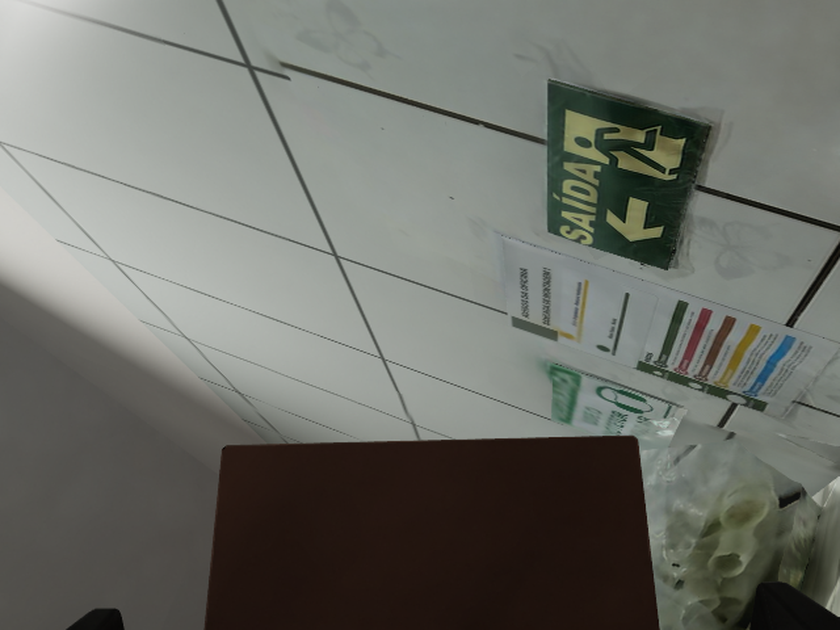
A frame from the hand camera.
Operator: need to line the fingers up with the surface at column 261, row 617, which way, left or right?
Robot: Left
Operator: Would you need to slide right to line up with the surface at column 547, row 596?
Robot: Yes
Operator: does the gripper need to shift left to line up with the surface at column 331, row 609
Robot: Yes
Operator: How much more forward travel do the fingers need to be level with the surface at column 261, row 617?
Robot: 10 mm
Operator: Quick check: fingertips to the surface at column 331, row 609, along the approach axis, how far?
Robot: 11 mm
